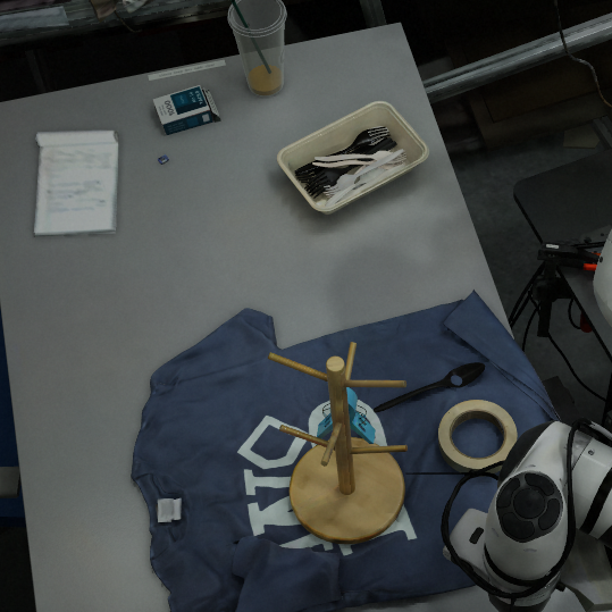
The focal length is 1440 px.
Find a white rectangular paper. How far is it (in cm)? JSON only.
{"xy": [77, 195], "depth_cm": 237.1}
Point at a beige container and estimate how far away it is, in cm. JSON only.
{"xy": [294, 158], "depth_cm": 236.2}
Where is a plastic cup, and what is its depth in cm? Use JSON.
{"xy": [269, 59], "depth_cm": 240.0}
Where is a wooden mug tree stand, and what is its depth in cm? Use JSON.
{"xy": [326, 503], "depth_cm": 201.7}
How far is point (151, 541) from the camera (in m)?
2.006
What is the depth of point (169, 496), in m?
2.052
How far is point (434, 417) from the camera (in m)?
2.103
